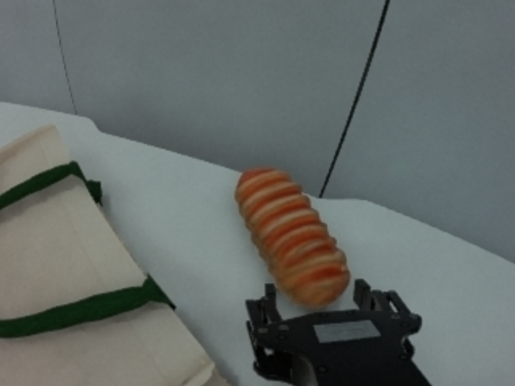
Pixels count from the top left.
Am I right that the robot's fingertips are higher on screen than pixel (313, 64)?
No

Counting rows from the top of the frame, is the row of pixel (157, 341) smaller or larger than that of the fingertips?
Larger

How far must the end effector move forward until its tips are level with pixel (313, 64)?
Approximately 6.7 centimetres

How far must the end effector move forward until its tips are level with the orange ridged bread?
Approximately 4.1 centimetres

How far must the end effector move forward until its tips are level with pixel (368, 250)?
Approximately 7.4 centimetres

